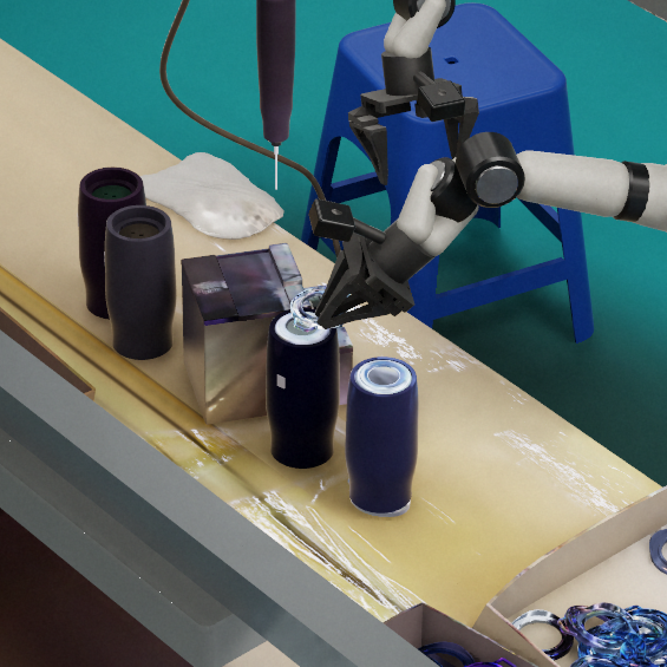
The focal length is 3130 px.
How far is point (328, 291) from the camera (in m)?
3.390
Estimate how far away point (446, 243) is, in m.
3.354
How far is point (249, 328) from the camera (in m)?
3.507
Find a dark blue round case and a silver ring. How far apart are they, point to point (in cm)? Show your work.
Dark blue round case: at (368, 468), depth ≈ 340.0 cm
Silver ring: at (298, 316), depth ≈ 340.7 cm
Difference in the image plane ≈ 18.1 cm
Depth difference = 340.7 - 340.0 = 0.7 cm
Distance = sqrt(difference in the image plane^2 + depth difference^2) = sqrt(18.1^2 + 0.7^2) = 18.1 cm
